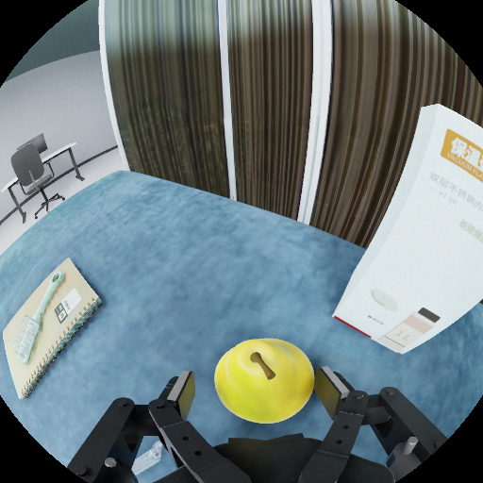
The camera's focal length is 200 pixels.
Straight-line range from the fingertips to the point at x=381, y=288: 11.9cm.
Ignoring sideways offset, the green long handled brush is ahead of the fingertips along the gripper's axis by 3.3cm.
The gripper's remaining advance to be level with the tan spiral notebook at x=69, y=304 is 6.7cm.
